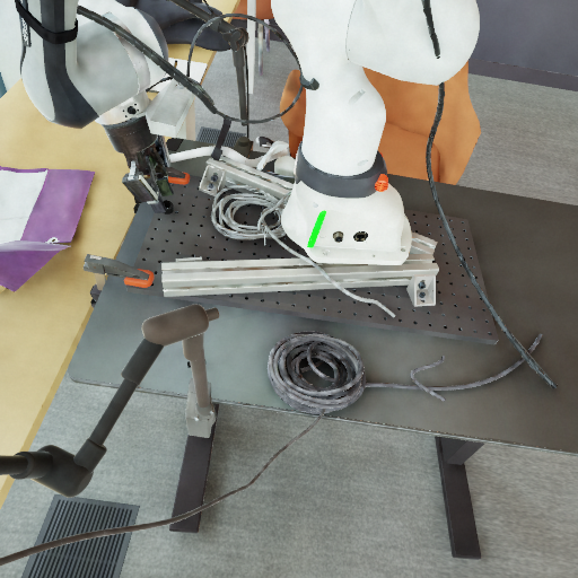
From where the picture was taken, the point at (182, 464) is about 140.1 centimetres away.
Relative to the camera, the aluminium bar at (202, 274) sits at a depth of 74.7 centimetres.
The direct distance between the aluminium bar at (202, 274) and the white cable at (209, 150) works out to 30.8 centimetres.
